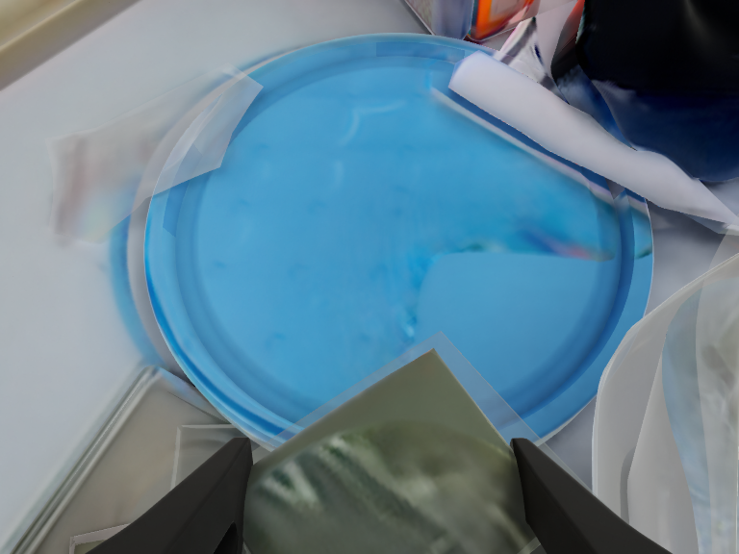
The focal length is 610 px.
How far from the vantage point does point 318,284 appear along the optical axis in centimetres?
38.1

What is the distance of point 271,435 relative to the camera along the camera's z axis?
1.084ft

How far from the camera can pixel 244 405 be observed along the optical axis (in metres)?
0.34

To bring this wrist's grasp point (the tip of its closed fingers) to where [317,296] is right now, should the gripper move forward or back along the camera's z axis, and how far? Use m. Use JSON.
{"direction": "forward", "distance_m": 0.264}

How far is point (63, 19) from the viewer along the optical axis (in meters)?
0.54

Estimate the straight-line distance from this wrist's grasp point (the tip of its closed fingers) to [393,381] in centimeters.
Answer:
1.5

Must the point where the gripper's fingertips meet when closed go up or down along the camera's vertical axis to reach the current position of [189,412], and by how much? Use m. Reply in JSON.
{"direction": "down", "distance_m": 0.048}

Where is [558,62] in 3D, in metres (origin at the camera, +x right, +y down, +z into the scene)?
(0.136, -0.155, 0.440)

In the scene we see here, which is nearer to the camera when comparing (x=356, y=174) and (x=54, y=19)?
(x=356, y=174)

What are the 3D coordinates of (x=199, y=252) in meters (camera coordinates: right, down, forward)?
(-0.110, -0.016, 0.394)

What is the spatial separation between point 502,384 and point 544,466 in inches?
10.28

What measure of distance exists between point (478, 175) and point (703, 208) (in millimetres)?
141

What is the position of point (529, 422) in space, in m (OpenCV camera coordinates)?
(0.087, 0.079, 0.332)

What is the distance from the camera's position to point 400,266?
386 millimetres

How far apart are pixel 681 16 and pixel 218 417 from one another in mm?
390

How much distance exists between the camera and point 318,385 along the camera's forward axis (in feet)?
1.15

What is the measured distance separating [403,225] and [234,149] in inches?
5.31

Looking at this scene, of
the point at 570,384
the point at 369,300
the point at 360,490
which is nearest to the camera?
the point at 360,490

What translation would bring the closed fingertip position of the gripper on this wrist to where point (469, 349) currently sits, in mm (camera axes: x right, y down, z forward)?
(57, 8, 246)

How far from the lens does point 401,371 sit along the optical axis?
0.385 ft

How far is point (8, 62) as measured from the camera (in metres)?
0.51

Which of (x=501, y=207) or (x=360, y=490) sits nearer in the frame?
(x=360, y=490)

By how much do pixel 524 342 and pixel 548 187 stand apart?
116mm

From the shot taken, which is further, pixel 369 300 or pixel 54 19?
pixel 54 19

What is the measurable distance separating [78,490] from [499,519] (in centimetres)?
33.3

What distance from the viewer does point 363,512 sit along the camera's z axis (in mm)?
99

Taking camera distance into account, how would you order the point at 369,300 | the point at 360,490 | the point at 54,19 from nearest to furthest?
the point at 360,490
the point at 369,300
the point at 54,19
